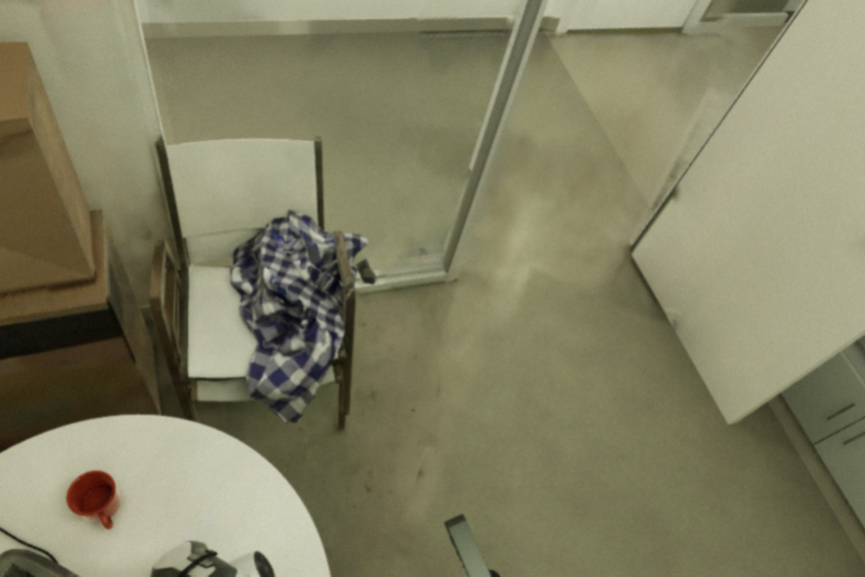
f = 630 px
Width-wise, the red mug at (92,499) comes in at 0.11 metres.
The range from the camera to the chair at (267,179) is 1.87 metres.
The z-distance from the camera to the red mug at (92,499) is 1.35 metres.
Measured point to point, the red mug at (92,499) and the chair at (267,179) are 0.97 metres apart.
